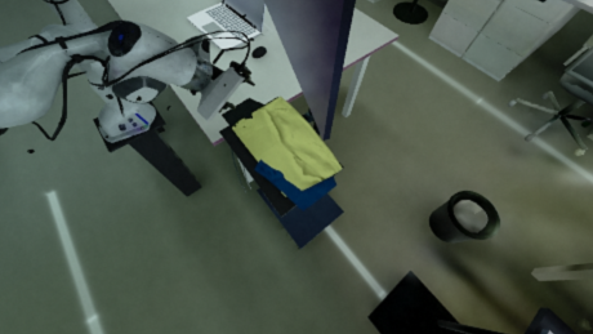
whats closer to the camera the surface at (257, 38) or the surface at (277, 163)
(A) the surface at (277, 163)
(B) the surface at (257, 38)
A
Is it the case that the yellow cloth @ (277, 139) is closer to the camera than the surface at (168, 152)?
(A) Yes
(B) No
A
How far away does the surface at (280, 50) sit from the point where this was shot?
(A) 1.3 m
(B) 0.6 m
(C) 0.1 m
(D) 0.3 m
A
